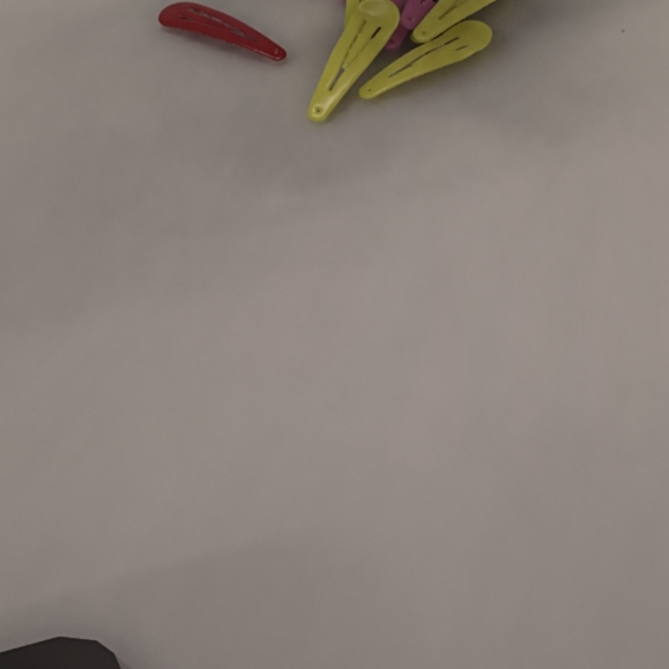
* **the yellow hair clip located at 471,4 depth (inches):** 9
* **the red hair clip located at 209,30 distance to camera (inches):** 9
* **distance from camera to pixel 61,550 (inches):** 6
* **nearer item, pixel 13,290 vs pixel 246,72:** pixel 13,290
* **distance camera to pixel 194,258 (inches):** 7
